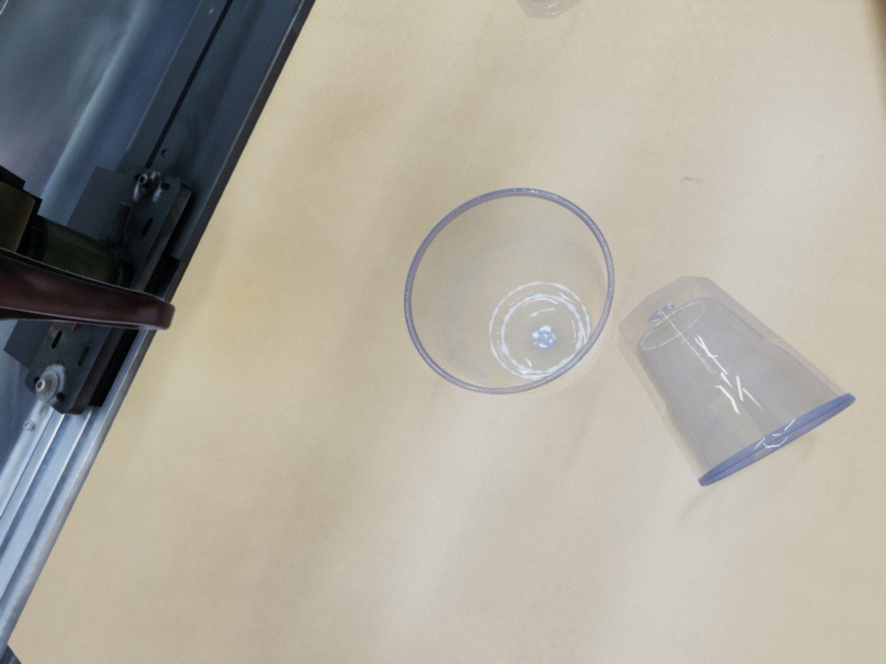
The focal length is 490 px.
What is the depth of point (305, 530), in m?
0.299
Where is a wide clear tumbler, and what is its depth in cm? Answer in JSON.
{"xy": [520, 283], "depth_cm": 26.4}
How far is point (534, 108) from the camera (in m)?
0.310
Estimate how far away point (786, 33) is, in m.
0.261
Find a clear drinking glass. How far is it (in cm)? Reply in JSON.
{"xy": [697, 367], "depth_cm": 19.0}
